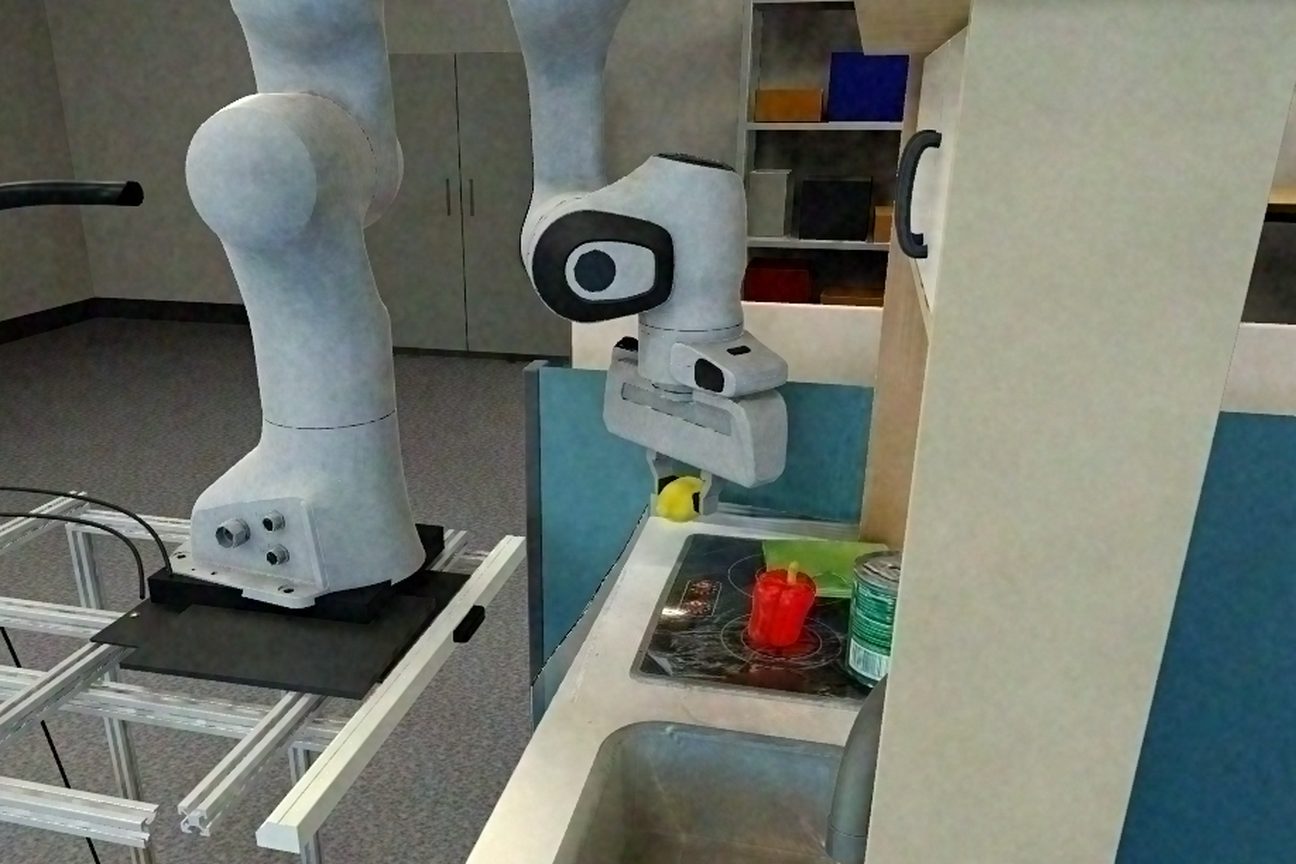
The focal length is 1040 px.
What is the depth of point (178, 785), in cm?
168.7
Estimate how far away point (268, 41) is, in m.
0.770
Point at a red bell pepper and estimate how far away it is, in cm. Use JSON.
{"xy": [792, 589], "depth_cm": 76.8}
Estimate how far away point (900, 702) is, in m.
0.352
